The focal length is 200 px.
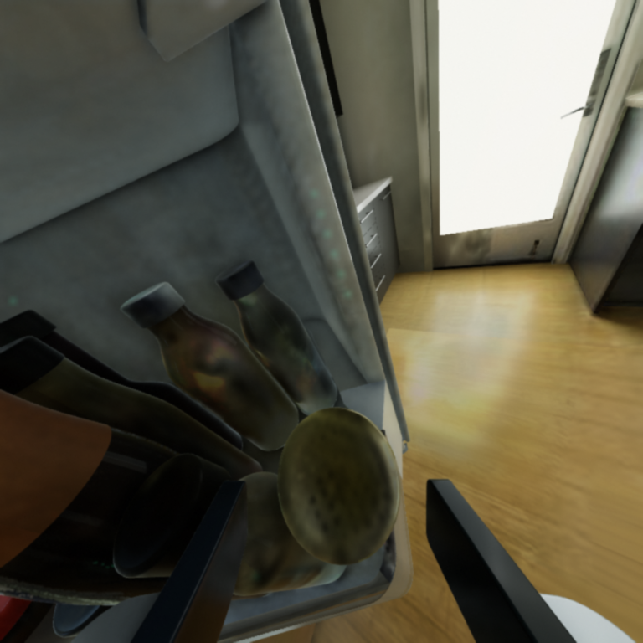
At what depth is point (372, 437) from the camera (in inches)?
3.56

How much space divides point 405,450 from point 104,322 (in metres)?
0.33

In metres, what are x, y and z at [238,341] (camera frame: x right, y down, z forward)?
(-0.075, 0.018, 0.184)

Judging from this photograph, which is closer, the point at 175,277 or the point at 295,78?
the point at 295,78

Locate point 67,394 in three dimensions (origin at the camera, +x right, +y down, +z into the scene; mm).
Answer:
(-132, 38, 106)

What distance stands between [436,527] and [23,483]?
12.5 cm

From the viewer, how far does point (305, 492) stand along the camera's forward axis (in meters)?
0.08

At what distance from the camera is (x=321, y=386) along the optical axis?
22.7 cm

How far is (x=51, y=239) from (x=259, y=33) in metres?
0.22

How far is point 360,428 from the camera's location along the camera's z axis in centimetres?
9.2

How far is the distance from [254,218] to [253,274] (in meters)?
0.06

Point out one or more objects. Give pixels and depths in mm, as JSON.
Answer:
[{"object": "bottle", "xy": [211, 368], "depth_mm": 159}]

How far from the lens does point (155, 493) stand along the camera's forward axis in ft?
0.24

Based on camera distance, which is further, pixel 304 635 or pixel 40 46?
pixel 304 635

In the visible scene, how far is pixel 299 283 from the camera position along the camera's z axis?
216mm

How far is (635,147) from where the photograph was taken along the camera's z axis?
0.97 meters

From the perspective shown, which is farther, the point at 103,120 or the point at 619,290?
the point at 619,290

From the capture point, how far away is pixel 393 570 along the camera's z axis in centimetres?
8.4
